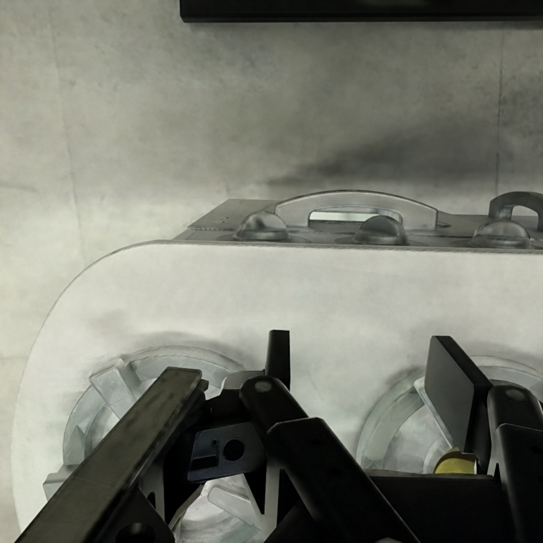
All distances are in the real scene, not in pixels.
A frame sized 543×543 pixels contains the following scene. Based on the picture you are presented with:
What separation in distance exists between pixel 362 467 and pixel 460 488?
19.2cm

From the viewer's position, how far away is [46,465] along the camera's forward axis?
28.9 cm

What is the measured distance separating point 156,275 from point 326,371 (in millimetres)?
109

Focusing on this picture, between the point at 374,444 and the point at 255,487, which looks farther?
the point at 374,444

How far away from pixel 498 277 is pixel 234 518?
0.206 m

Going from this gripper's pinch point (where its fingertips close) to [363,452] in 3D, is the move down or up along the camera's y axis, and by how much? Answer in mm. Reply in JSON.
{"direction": "down", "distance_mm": 72}

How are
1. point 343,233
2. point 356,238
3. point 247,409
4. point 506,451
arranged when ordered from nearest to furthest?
point 506,451 → point 247,409 → point 356,238 → point 343,233

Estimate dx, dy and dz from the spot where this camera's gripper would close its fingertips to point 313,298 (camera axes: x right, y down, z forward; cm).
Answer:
(-0.7, -1.4, 9.2)

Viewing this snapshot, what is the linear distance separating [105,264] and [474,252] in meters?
0.199

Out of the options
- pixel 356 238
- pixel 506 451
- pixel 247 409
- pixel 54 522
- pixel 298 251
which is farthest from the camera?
pixel 356 238

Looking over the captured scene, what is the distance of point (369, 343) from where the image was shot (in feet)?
0.881

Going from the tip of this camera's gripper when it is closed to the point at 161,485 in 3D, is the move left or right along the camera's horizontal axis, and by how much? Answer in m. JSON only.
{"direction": "left", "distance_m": 0.053}

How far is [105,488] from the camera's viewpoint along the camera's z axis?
0.081 m

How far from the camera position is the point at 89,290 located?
10.44 inches

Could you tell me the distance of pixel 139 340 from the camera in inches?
10.66

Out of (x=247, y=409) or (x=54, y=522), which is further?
(x=247, y=409)

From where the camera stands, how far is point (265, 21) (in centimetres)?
62.9

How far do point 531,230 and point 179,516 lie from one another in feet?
1.258

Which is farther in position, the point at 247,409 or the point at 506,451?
the point at 247,409

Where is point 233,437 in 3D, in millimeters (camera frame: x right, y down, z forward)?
(-9, 41, 118)

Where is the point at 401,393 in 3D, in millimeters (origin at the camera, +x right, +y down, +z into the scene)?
(71, 67, 264)

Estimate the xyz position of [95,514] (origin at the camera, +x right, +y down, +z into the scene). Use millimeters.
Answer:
(-28, 38, 75)

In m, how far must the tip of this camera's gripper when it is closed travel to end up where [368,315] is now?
0.096

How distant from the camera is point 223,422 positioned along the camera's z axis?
0.116 m

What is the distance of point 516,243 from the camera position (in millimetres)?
287

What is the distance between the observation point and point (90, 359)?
0.899 feet

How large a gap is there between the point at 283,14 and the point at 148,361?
52.2 cm
